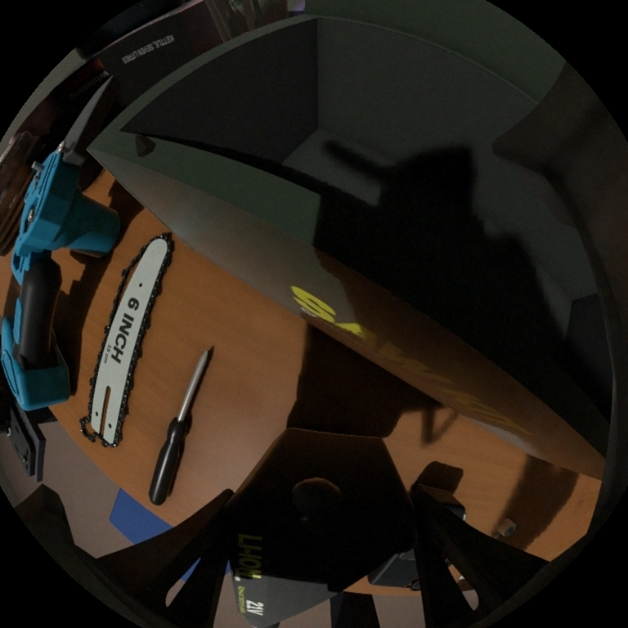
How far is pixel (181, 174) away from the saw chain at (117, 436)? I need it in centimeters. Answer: Close to 21.5 centimeters.
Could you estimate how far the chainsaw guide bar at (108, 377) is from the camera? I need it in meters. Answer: Its depth is about 0.153 meters.
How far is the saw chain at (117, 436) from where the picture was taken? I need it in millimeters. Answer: Close to 144 millimeters.
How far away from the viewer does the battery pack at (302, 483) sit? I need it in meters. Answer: Roughly 0.068 meters from the viewpoint.
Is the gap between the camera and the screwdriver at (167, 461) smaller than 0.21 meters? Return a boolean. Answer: true
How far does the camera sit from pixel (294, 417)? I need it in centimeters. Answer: 15.2 centimeters or so.
